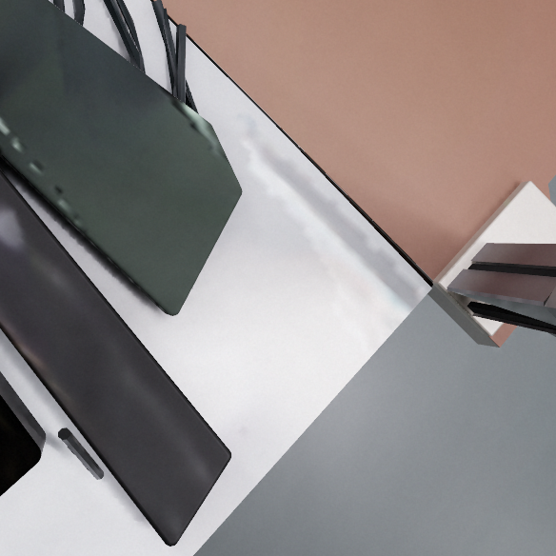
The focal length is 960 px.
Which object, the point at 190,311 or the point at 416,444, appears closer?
the point at 190,311

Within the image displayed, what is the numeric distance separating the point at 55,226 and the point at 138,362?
0.098 m

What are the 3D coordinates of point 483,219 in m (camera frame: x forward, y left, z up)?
(0.597, -0.127, 0.036)

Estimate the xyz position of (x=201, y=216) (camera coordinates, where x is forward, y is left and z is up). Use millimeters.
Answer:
(530, 42, 34)

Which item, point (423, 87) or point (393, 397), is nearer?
point (423, 87)

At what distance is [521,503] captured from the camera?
137.2 centimetres

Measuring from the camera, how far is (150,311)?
0.559m

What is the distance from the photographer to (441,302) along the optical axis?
0.618 meters

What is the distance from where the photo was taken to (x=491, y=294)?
0.508 m

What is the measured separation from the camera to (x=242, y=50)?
568 millimetres

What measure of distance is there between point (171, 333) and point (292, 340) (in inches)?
2.84

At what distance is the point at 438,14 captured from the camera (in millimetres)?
592

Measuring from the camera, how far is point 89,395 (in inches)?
19.98

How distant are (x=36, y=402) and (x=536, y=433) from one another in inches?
38.71

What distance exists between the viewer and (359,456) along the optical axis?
132.7 cm

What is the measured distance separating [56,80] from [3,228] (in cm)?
8.5

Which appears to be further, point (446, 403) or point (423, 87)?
point (446, 403)
